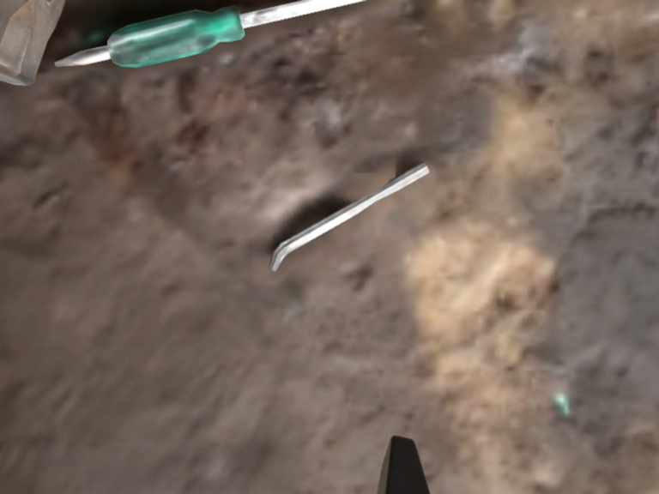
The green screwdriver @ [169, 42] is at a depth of 0.445 metres.
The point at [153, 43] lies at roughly 0.444 metres from the camera.
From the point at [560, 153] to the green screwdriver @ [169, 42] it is 0.184 metres.
